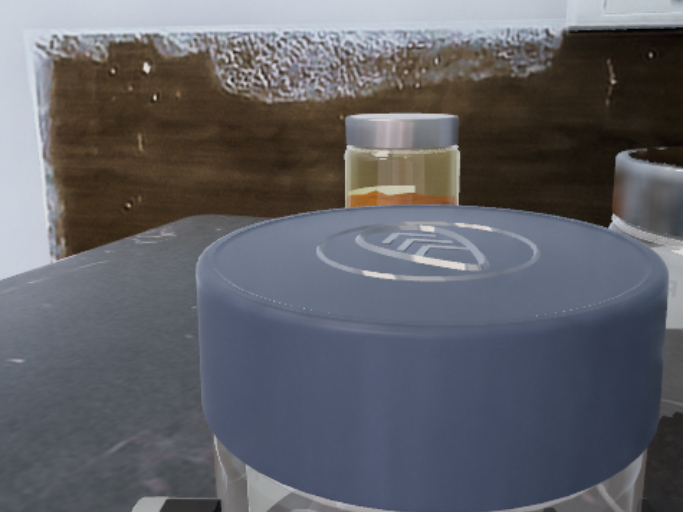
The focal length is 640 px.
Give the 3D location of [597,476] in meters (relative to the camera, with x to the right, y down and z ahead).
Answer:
(0.037, 0.032, 0.093)

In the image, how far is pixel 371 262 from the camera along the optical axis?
115mm

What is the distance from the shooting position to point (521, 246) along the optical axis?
0.123 metres

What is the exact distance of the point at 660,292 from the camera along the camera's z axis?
0.097 meters

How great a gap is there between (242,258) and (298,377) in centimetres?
3.6

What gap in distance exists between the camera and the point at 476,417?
85 mm

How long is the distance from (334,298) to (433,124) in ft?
1.063

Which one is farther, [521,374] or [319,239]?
[319,239]

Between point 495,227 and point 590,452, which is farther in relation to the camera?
point 495,227

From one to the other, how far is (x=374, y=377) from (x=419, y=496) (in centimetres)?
1.8

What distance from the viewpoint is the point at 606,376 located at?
0.294 ft

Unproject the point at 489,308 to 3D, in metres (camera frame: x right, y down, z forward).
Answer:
(0.021, 0.008, 0.091)

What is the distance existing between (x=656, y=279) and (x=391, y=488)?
0.053m

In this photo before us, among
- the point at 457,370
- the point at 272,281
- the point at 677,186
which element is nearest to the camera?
the point at 457,370

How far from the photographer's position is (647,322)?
0.308ft

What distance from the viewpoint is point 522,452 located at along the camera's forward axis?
0.087 metres

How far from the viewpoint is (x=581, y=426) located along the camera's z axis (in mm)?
89

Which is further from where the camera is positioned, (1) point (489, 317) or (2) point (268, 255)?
(2) point (268, 255)

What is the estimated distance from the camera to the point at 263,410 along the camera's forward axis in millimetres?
96

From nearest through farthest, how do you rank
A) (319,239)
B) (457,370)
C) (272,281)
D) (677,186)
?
1. (457,370)
2. (272,281)
3. (319,239)
4. (677,186)

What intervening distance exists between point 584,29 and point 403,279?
65.4cm

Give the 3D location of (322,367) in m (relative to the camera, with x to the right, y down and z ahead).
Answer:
(-0.002, 0.015, 0.088)

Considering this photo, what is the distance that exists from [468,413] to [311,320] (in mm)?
24
